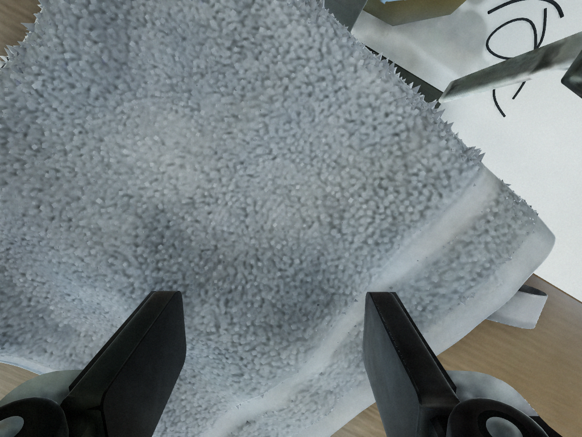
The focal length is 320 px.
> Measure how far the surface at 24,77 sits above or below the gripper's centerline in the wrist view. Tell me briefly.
That's 0.064 m up, gripper frame.
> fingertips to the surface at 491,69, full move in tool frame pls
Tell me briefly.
0.127 m right, 0.087 m up and 0.133 m forward, gripper frame.
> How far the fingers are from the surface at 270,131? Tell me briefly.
roughly 0.055 m
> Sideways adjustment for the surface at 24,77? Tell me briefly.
I'd say 0.071 m left.
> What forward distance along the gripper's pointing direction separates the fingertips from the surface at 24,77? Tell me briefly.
Approximately 0.018 m.
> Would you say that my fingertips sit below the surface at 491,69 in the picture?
Yes.
